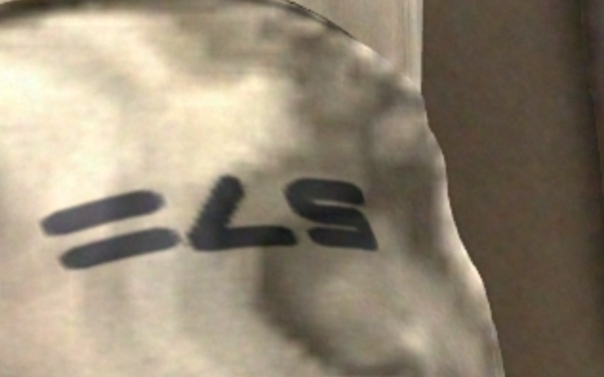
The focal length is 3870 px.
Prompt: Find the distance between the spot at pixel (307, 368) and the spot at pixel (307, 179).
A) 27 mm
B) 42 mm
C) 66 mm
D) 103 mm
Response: B

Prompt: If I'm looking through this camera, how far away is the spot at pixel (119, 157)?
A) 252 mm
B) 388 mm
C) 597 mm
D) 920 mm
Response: C

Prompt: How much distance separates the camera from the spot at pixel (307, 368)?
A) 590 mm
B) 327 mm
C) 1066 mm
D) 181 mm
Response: A

